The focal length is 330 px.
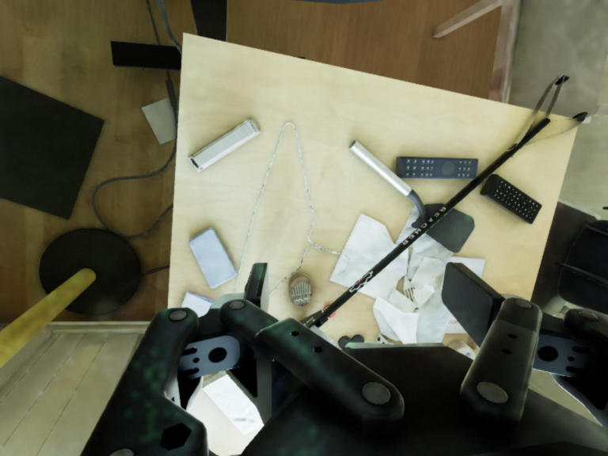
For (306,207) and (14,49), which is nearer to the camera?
(306,207)

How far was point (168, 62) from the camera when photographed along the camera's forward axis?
3.649 ft

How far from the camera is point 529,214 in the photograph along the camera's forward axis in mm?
790

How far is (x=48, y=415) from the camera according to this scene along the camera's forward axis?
0.895 m

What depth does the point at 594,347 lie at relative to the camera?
106mm

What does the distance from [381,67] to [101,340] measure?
5.146ft

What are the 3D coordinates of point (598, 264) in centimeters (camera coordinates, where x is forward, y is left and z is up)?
(110.6, -98.6, -12.0)

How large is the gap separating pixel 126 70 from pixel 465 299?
139.6cm

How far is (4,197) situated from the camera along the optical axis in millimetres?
1175

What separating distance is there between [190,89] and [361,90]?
323 millimetres

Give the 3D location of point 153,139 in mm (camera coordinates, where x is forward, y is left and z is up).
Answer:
(1256, 570, 335)

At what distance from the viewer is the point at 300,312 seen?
28.59 inches

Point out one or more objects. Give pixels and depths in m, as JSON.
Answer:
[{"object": "grey stapler", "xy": [212, 150], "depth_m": 0.575}, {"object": "grey eraser", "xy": [206, 248], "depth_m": 0.631}, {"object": "small black remote", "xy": [516, 208], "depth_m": 0.776}, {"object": "barrier post", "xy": [95, 279], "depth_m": 1.256}]

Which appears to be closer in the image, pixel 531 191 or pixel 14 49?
pixel 531 191

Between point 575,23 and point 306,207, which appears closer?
point 306,207

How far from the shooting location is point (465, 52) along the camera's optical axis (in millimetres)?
1489

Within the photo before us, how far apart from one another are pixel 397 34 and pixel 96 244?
1.476 metres

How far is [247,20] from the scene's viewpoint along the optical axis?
124.8cm
